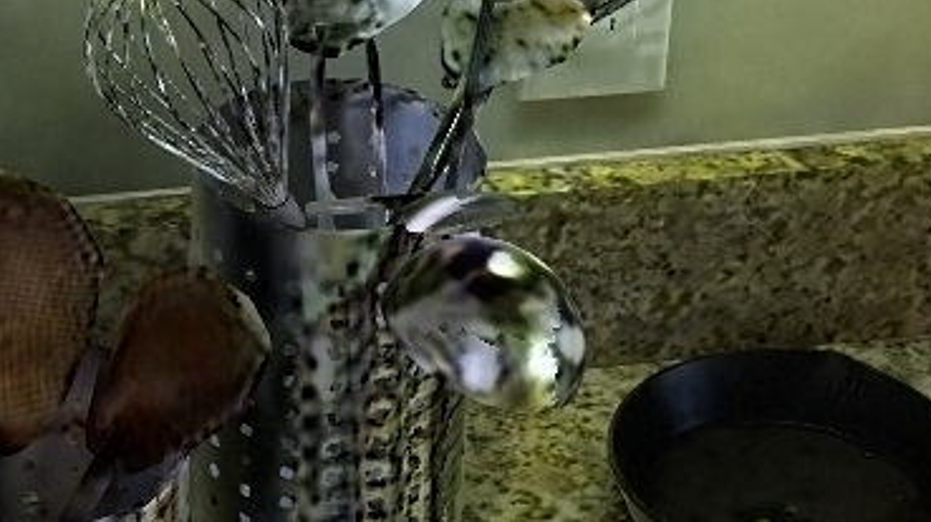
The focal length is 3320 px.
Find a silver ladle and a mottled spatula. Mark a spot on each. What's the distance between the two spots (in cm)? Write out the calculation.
Silver ladle: at (513, 321), depth: about 118.4 cm
Mottled spatula: at (543, 44), depth: about 132.7 cm
Gap in the image plane: about 9.6 cm
Depth gap = 132.7 - 118.4 = 14.3 cm
Distance = sqrt(gap in the image plane^2 + depth gap^2) = sqrt(9.6^2 + 14.3^2) = 17.2 cm
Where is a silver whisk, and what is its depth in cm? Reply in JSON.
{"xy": [273, 205], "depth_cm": 135.4}
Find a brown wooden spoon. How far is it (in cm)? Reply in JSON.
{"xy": [162, 379], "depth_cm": 118.6}
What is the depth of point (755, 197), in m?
1.503
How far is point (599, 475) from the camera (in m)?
1.457
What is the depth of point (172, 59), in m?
1.443
